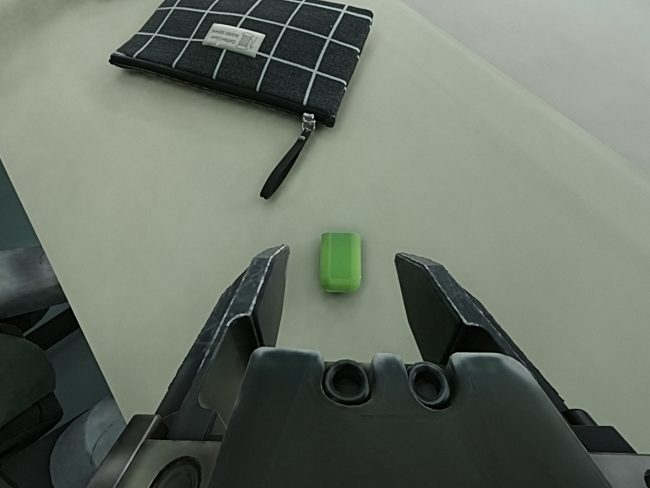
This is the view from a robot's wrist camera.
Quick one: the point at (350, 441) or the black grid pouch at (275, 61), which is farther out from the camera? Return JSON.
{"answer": "black grid pouch at (275, 61)"}
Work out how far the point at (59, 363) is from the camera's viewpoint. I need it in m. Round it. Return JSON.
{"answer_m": 0.86}
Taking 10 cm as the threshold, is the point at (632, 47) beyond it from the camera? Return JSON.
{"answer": true}
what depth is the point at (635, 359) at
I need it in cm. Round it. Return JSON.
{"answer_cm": 14}
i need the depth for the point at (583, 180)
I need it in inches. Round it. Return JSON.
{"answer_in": 7}
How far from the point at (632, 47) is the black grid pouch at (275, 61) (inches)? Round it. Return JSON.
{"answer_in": 13}
